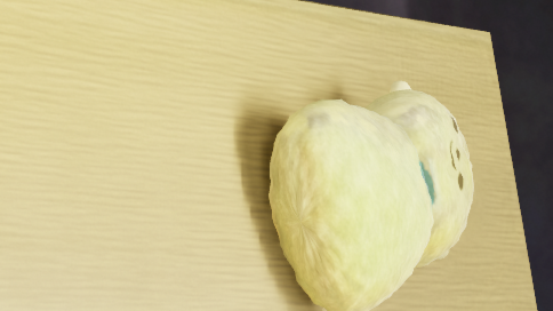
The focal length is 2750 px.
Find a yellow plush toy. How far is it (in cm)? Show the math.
Pixel: (391, 208)
Endpoints: (350, 105), (396, 290)
Apparent size = √((396 - 350)² + (290 - 105)²) = 191 px
True size ≈ 13.0 cm
Depth = focal length × true size / apparent size = 2750 × 13.0 / 191 = 187.2 cm
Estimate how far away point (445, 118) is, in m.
1.937
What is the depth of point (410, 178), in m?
1.866
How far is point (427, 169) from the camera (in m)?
1.902
